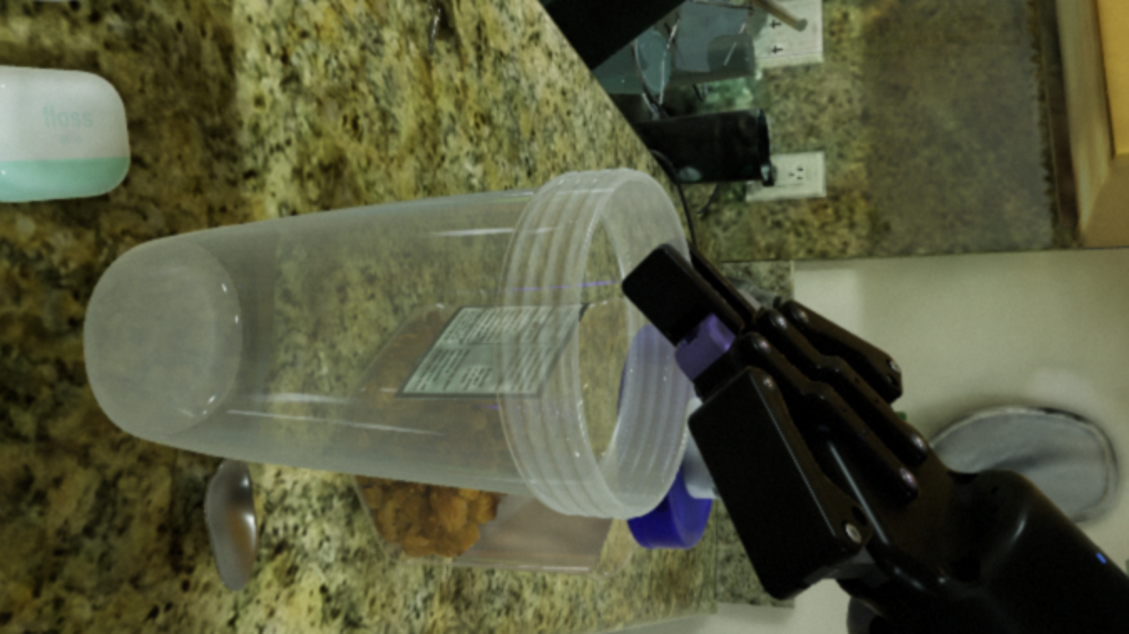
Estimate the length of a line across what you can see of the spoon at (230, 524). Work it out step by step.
Real span: about 5.3 cm
Endpoints: (221, 461), (241, 588)
Span in pixels = sqrt((241 - 221)^2 + (588 - 461)^2) = 129 px
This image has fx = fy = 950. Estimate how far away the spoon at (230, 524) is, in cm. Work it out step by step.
Depth = focal length * real span / span in pixels = 950 * 5.3 / 129 = 39.0 cm
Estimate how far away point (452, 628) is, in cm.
59.2
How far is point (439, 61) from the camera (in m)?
0.614
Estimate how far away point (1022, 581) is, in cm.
26.3
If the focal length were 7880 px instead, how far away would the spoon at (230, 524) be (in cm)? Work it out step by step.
Depth = focal length * real span / span in pixels = 7880 * 5.3 / 129 = 323.8 cm
